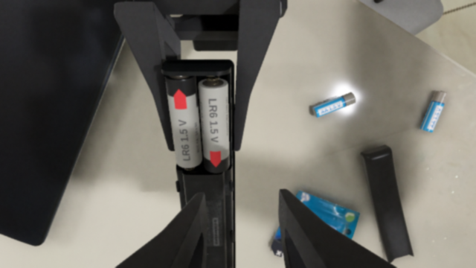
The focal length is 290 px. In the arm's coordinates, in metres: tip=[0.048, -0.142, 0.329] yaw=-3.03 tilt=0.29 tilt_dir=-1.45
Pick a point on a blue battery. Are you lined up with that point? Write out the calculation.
Blue battery: at (428, 124)
Where the gripper would land: (237, 116)
Gap right in the picture: about 0.228 m
Gap up in the picture: about -0.019 m
Picture right, in the arm's axes = (cos(yaw), sin(yaw)) = (cos(-3.03), sin(-3.03)) = (-0.994, -0.111)
Picture up, in the arm's axes = (-sin(yaw), cos(yaw)) = (0.111, -0.994)
Move = gap right * picture right + gap up * picture up = 0.228 * (-0.994, -0.111) + (-0.019) * (0.111, -0.994) = (-0.229, -0.006) m
Target = tip + move = (0.048, -0.142) + (-0.229, -0.006) = (-0.181, -0.148) m
Length of the move = sqrt((-0.229)^2 + (-0.006)^2) = 0.229 m
Lined up (within 0.02 m)? 0.229 >= 0.02, so no
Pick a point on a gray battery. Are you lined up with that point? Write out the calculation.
Gray battery: at (211, 119)
Where the gripper would land: (237, 116)
Gap right in the picture: about -0.013 m
Gap up in the picture: about 0.029 m
Picture right, in the arm's axes = (cos(yaw), sin(yaw)) = (cos(-3.03), sin(-3.03)) = (-0.994, -0.111)
Picture up, in the arm's axes = (-sin(yaw), cos(yaw)) = (0.111, -0.994)
Move = gap right * picture right + gap up * picture up = -0.013 * (-0.994, -0.111) + 0.029 * (0.111, -0.994) = (0.016, -0.027) m
Target = tip + move = (0.048, -0.142) + (0.016, -0.027) = (0.064, -0.169) m
Length of the move = sqrt(0.016^2 + (-0.027)^2) = 0.031 m
Lined up (within 0.02 m)? 0.031 >= 0.02, so no
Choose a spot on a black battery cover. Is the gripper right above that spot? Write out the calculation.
Black battery cover: at (399, 246)
Where the gripper would land: (237, 116)
Gap right in the picture: about 0.204 m
Gap up in the picture: about -0.180 m
Picture right, in the arm's axes = (cos(yaw), sin(yaw)) = (cos(-3.03), sin(-3.03)) = (-0.994, -0.111)
Picture up, in the arm's axes = (-sin(yaw), cos(yaw)) = (0.111, -0.994)
Move = gap right * picture right + gap up * picture up = 0.204 * (-0.994, -0.111) + (-0.180) * (0.111, -0.994) = (-0.223, 0.156) m
Target = tip + move = (0.048, -0.142) + (-0.223, 0.156) = (-0.175, 0.014) m
Length of the move = sqrt((-0.223)^2 + 0.156^2) = 0.272 m
Lined up (within 0.02 m)? 0.272 >= 0.02, so no
